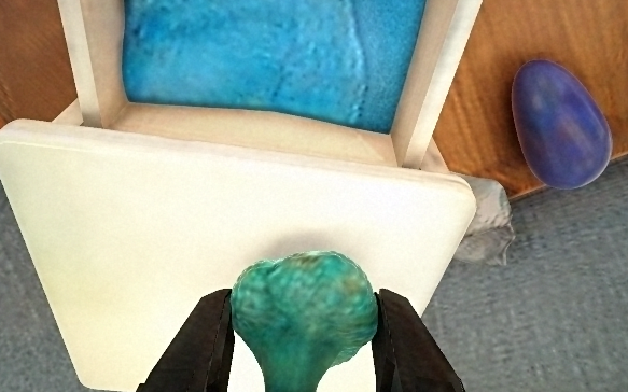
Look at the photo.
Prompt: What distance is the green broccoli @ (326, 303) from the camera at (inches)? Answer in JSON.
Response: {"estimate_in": 4.8}

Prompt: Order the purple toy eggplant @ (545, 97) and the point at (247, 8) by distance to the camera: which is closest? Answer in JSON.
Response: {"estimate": "point at (247, 8)"}

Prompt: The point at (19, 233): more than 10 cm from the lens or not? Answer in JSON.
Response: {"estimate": true}

